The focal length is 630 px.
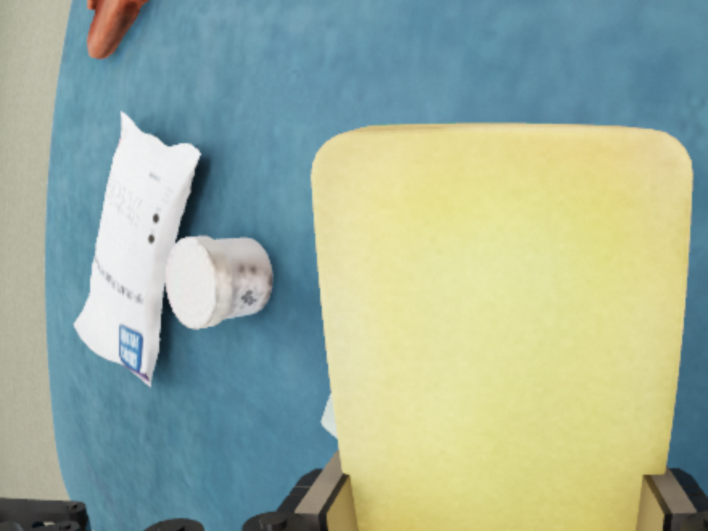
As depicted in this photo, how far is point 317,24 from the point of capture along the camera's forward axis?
1.199 ft

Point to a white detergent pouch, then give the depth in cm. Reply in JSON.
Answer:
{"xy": [129, 300], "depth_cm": 45.9}

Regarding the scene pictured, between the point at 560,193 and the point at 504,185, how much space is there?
10mm

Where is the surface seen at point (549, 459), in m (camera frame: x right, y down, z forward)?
(0.039, 0.039, 0.120)

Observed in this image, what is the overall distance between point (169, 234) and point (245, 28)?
0.148m

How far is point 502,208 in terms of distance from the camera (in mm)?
110

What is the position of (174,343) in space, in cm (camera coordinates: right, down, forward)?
(-14.1, 5.7, 48.0)

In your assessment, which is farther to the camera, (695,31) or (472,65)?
(472,65)

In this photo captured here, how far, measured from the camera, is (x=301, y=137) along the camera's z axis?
0.377 metres

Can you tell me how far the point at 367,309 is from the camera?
120mm

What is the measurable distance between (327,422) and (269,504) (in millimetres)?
123

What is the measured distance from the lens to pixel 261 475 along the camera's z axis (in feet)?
1.403

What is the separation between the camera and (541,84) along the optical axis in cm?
27.8

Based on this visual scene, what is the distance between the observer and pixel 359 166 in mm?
114

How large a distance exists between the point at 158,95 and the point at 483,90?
286mm

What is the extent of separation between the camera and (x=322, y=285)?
12.1 centimetres

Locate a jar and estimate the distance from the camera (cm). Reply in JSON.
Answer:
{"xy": [246, 292], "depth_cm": 38.2}

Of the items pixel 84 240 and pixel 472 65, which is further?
pixel 84 240
